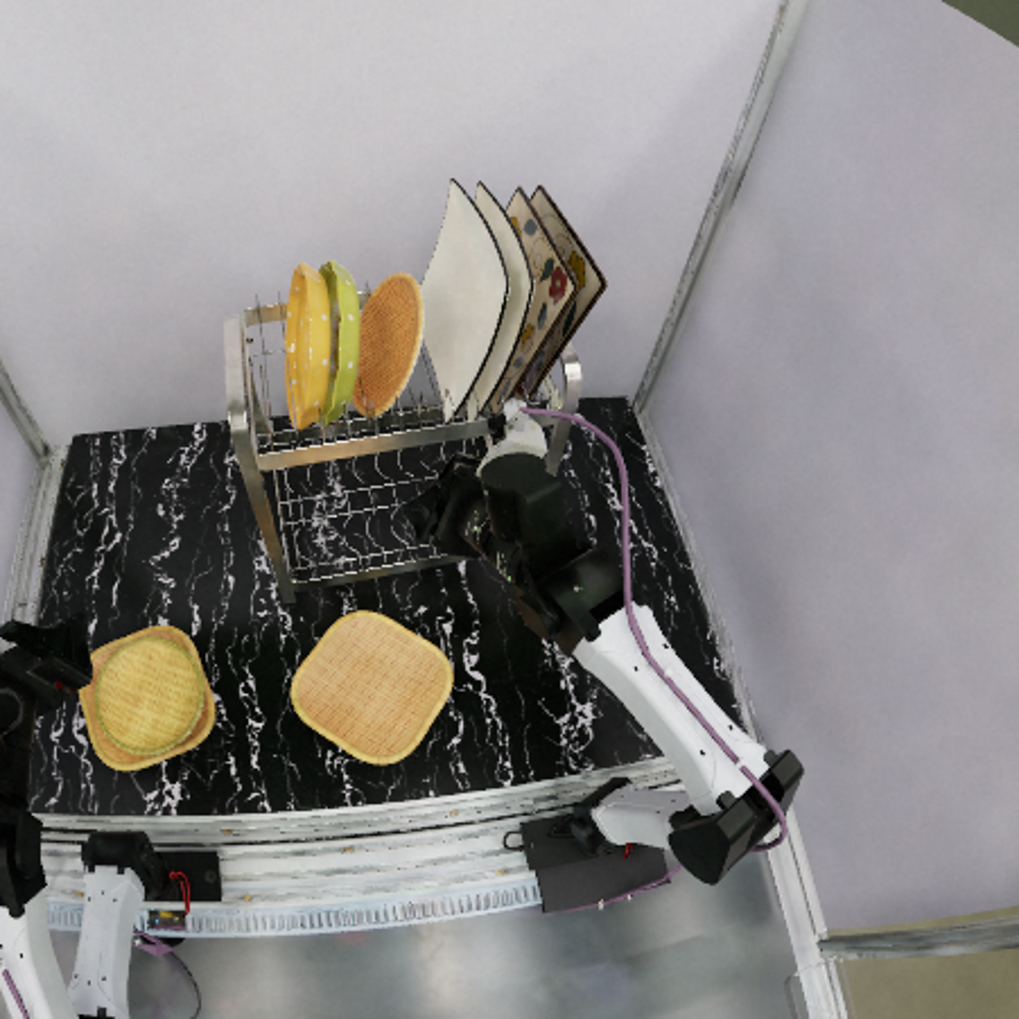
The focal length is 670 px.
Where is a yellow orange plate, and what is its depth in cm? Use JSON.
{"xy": [315, 306], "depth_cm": 67.3}
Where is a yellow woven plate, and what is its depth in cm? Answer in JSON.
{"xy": [143, 674], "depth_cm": 86.3}
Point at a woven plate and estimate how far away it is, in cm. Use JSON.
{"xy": [392, 706], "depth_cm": 91.4}
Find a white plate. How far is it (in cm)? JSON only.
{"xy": [475, 274], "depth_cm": 75.2}
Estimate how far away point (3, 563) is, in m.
0.940
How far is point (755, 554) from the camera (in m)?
1.002
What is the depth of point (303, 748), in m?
0.866
